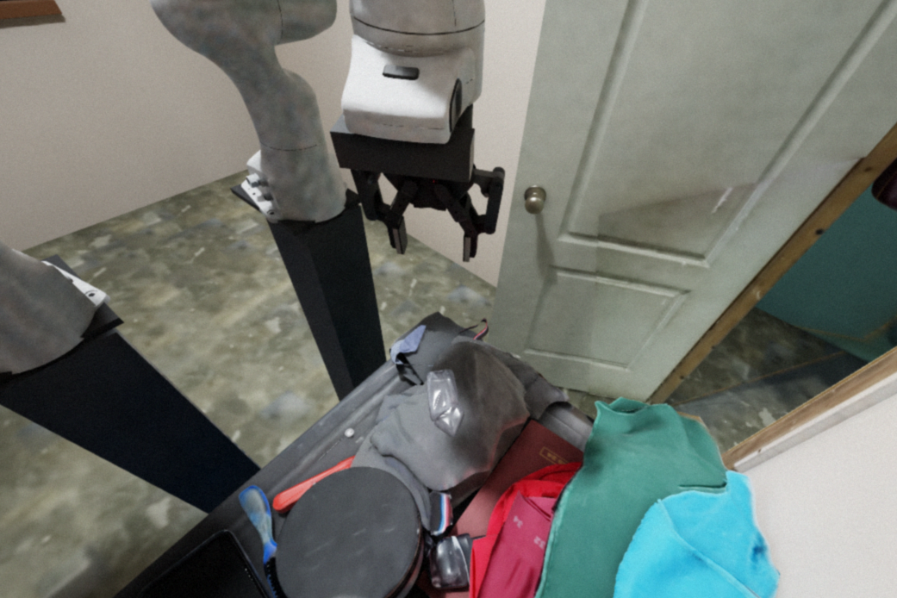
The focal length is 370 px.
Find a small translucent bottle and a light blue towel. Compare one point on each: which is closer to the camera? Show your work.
Small translucent bottle: at (443, 391), depth ≈ 45.0 cm
Light blue towel: at (696, 558), depth ≈ 31.2 cm
Depths: 31.2 < 45.0
Answer: light blue towel
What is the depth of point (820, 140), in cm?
88.7
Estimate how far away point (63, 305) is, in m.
0.51
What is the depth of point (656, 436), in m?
0.48
